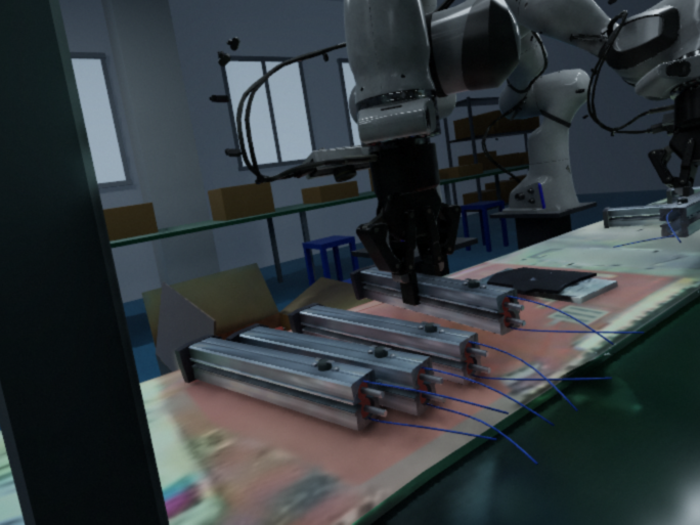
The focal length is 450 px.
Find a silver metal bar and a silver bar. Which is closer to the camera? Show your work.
Silver metal bar: pixel (438, 297), depth: about 47.2 cm
Silver bar: pixel (283, 372), depth: about 37.5 cm
Comparison: 37.5 < 47.2
Answer: silver bar
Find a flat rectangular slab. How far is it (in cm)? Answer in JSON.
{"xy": [581, 288], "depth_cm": 55.8}
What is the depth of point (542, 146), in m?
1.281
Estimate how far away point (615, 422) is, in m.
0.308
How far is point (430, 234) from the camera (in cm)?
50.0
